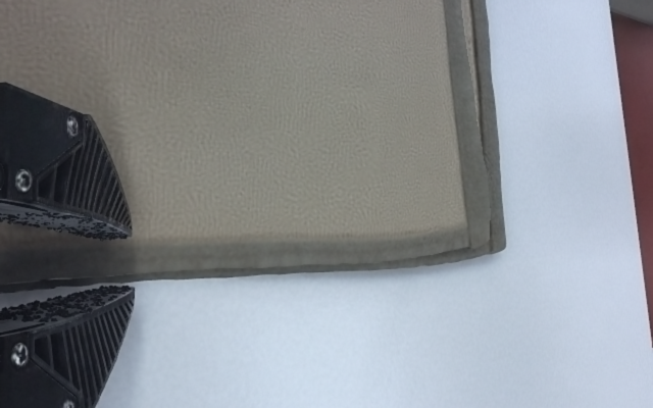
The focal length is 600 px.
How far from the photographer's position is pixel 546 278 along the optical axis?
1.222ft

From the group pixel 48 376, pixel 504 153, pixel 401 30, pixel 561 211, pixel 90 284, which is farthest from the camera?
pixel 561 211

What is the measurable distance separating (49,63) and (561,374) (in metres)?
0.33

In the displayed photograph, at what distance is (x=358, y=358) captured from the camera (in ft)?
0.89

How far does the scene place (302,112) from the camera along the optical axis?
10.01 inches

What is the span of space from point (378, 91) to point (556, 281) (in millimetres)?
187

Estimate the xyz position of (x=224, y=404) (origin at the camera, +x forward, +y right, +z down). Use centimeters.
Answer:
(22.8, -3.9, 7.6)

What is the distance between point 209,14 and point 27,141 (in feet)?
0.38

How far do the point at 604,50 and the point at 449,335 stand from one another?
27.2cm

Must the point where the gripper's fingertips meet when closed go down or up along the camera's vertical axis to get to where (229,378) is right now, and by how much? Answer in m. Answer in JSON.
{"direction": "down", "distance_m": 0.048}

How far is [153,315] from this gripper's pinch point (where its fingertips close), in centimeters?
2.6

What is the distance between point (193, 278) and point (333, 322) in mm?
70

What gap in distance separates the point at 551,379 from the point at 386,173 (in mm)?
186

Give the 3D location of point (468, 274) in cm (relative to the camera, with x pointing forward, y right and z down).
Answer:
(32.6, 7.7, 3.8)

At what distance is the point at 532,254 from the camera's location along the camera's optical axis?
365 mm

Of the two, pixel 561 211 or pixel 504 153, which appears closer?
pixel 504 153

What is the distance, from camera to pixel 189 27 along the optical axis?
223 mm

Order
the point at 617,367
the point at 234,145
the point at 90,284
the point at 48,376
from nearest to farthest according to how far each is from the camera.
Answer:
the point at 48,376 → the point at 90,284 → the point at 234,145 → the point at 617,367

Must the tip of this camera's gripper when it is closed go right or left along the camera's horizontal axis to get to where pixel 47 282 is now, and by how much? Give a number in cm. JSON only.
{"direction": "left", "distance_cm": 1.9}

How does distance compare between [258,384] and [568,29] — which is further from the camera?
[568,29]

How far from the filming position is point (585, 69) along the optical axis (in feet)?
1.41

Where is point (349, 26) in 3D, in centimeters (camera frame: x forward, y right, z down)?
(27.5, 1.1, -8.2)

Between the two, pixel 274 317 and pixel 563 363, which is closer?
pixel 274 317

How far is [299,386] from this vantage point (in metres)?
0.25

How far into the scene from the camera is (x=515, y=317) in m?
0.35

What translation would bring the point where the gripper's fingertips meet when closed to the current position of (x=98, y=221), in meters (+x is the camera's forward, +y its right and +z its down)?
(-0.033, 0.006, -0.015)

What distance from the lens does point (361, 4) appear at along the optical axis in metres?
0.28
